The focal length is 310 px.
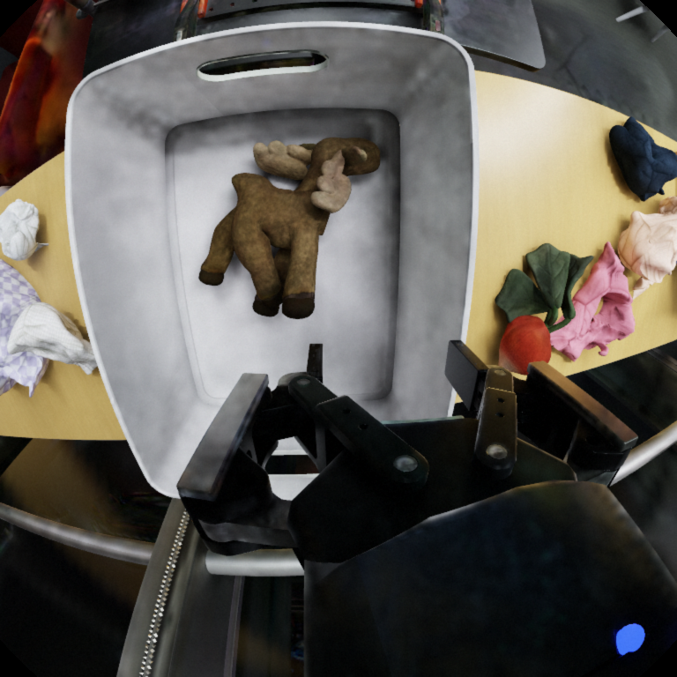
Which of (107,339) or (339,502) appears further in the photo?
(107,339)

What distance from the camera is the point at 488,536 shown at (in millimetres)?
33

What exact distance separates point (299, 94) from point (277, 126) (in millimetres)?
51

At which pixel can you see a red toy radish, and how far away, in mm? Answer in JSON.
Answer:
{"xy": [513, 300], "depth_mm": 359}

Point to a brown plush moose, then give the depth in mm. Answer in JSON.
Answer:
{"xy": [272, 209], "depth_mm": 269}

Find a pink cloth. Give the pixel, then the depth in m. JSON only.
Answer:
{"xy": [610, 272], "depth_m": 0.340}

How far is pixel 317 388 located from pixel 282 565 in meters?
0.317

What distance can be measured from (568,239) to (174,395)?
56.2cm

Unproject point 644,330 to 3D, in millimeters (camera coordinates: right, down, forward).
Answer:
(631, -17, 422)

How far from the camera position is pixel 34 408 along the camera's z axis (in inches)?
15.58

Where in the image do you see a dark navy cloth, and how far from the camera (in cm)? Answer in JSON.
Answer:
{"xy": [645, 163], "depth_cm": 23.8}

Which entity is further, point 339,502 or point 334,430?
point 334,430

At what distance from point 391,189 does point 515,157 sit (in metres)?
0.176

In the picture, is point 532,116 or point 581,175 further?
point 581,175

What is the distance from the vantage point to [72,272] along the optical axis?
12.45 inches

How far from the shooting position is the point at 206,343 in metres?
0.366

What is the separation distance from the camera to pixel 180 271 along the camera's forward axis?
13.03 inches

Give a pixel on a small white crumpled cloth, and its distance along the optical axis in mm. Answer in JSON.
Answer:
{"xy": [13, 222], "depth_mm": 234}

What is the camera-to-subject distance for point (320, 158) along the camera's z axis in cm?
24.9

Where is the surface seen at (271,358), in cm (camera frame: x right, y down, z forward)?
(-8.2, 2.5, 38.0)

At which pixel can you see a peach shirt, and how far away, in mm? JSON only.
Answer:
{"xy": [654, 255], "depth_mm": 275}

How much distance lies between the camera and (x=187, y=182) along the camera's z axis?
0.951 feet

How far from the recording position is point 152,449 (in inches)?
10.53
